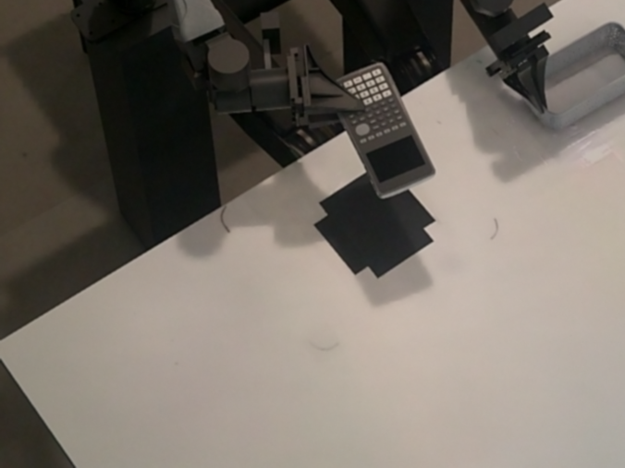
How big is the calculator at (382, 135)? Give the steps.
Physical span ~ 19.0 cm
Edge pixels: (353, 72), (408, 189)
Span in pixels = sqrt((408 - 353)**2 + (189 - 72)**2) = 129 px
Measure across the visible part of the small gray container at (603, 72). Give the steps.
Physical span ~ 10.4 cm
Edge pixels: (567, 44), (602, 105)
Span in pixels = sqrt((602 - 567)**2 + (105 - 44)**2) = 70 px
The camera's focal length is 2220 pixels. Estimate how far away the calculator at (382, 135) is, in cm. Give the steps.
Depth = focal length * physical span / span in pixels = 2220 * 19.0 / 129 = 327.0 cm
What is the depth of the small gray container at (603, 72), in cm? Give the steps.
Depth = focal length * physical span / span in pixels = 2220 * 10.4 / 70 = 329.8 cm
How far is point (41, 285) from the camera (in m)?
4.011
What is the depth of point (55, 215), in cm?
408.8
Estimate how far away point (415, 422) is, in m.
3.038
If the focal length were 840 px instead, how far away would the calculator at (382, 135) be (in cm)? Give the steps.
Depth = focal length * physical span / span in pixels = 840 * 19.0 / 129 = 123.7 cm
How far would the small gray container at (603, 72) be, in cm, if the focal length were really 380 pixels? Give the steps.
Depth = focal length * physical span / span in pixels = 380 * 10.4 / 70 = 56.5 cm
